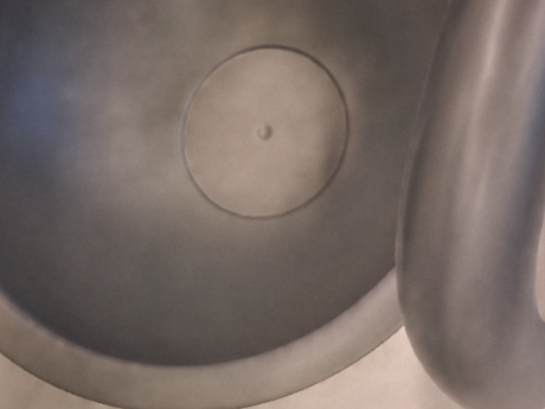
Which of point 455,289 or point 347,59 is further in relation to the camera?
point 347,59

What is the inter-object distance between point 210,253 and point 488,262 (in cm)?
24.0

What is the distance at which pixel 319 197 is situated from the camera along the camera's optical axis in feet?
1.429

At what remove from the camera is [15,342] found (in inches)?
15.22

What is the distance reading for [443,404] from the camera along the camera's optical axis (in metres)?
0.353

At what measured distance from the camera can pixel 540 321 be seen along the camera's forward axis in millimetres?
229

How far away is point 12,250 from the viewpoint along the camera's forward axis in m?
0.414

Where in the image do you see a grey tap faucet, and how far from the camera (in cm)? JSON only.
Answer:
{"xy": [487, 187], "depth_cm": 19.5}

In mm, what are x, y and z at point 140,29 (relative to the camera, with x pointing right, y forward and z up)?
(-38, 449, 51)

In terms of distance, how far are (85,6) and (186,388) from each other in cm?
12.7

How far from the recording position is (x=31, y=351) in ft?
1.262

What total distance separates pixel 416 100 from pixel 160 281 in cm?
8.6

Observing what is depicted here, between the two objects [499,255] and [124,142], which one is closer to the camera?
[499,255]

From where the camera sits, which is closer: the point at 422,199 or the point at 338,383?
the point at 422,199

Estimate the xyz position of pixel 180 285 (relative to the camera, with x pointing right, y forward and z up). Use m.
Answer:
(-0.025, 0.429, -0.022)

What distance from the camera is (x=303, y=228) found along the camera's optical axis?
433 millimetres

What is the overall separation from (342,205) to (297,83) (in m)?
0.040

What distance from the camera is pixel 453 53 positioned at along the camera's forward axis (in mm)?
196
